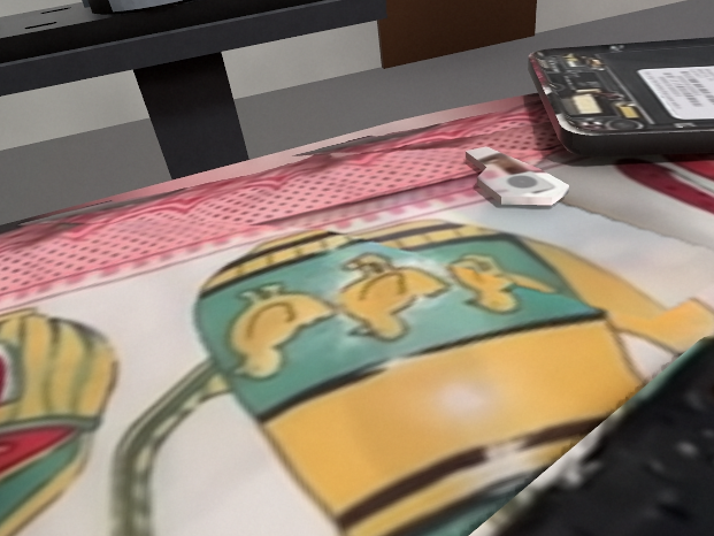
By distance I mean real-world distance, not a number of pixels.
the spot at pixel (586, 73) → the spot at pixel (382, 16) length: 13.7 cm
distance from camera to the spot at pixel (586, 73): 16.8 cm
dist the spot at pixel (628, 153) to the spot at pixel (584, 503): 9.7 cm
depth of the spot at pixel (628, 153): 13.4 cm
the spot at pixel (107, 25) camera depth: 25.2 cm
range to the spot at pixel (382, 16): 27.4 cm
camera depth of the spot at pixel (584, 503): 6.5 cm
